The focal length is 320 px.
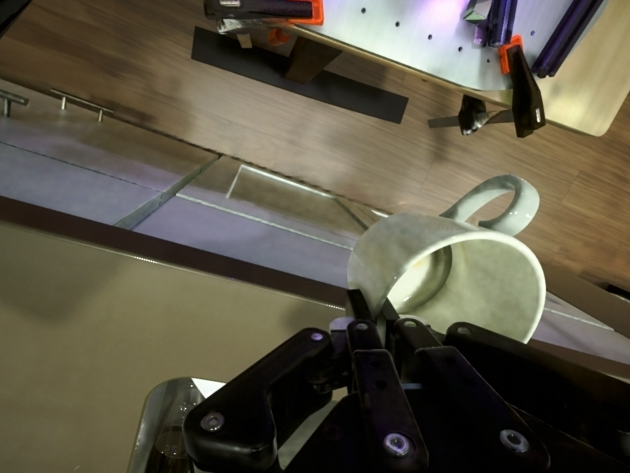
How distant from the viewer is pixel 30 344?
0.220 meters

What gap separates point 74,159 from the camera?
0.391 meters

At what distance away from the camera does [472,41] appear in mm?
373

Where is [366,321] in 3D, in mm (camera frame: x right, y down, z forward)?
(20, 34, 124)

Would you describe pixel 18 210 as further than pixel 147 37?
No

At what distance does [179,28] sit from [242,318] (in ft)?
3.350

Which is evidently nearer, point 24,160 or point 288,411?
point 288,411

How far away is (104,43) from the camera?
0.918 m

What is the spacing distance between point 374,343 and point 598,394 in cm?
6.1

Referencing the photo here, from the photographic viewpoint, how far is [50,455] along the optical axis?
25.2cm

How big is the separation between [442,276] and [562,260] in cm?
160.5

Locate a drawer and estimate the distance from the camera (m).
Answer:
(153, 171), 0.475 m

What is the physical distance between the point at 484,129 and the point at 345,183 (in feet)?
1.801

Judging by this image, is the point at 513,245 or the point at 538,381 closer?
the point at 538,381

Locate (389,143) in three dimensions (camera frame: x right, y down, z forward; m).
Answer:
(0.264, -0.328, 1.144)

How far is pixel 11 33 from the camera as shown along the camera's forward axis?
87.7 cm

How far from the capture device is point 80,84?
938 millimetres

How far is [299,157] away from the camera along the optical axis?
1.108 meters
